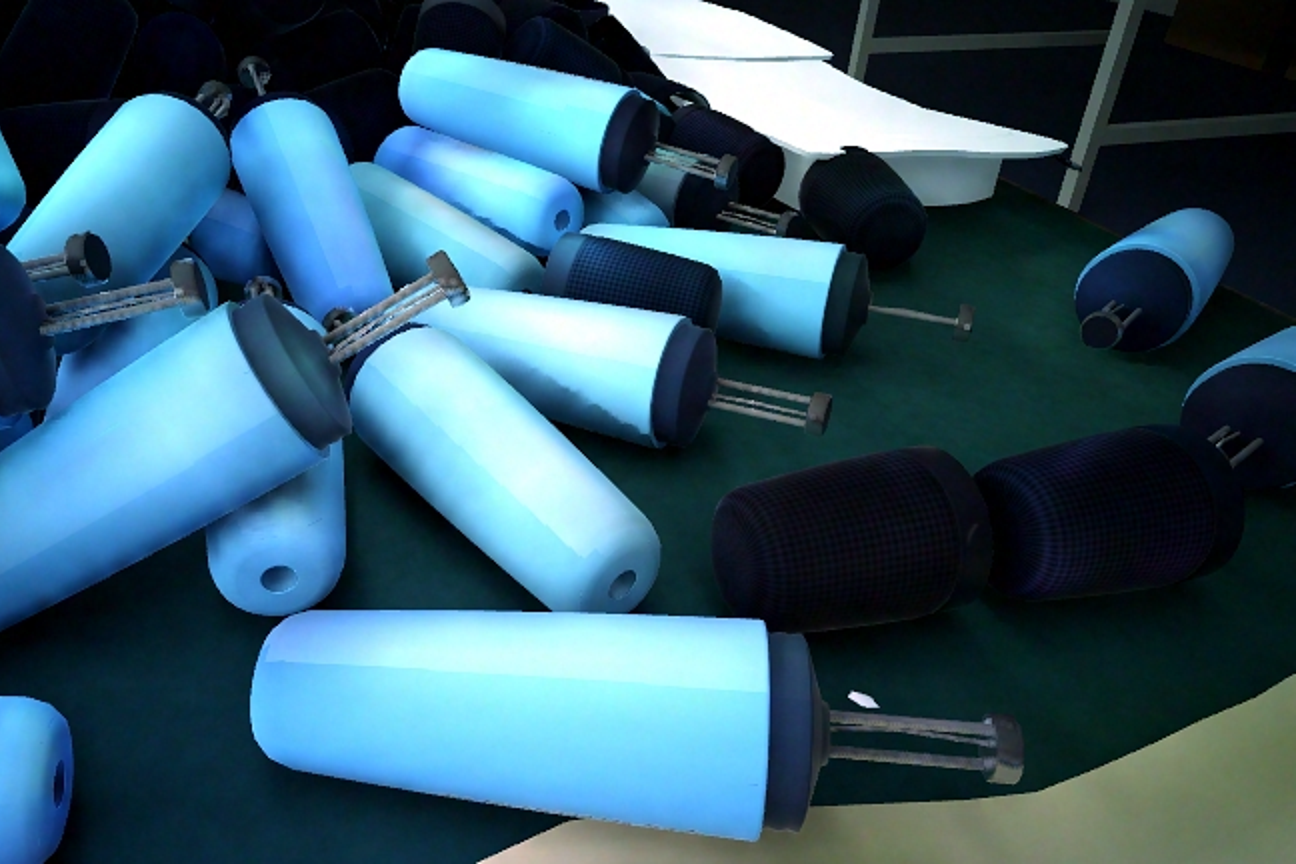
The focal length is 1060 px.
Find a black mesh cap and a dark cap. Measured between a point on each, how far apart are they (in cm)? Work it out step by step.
Black mesh cap: at (867, 517), depth ≈ 21.0 cm
Dark cap: at (1073, 533), depth ≈ 21.7 cm
Offset across the image ≈ 4.4 cm
Depth offset = 21.7 - 21.0 = 0.7 cm
Total distance = sqrt(offset across the image^2 + depth offset^2) = sqrt(4.4^2 + 0.7^2) = 4.5 cm
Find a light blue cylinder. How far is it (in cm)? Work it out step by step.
Position in the image: (609, 357)
Edges: (610, 435), (629, 308)
Span in pixels = sqrt((629 - 610)^2 + (435 - 308)^2) = 128 px
Actual span ≈ 3.4 cm
Distance = focal length * actual span / span in pixels = 1060 * 3.4 / 128 = 28.2 cm
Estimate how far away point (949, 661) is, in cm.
22.4
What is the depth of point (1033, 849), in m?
0.182
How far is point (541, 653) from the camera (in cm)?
17.3
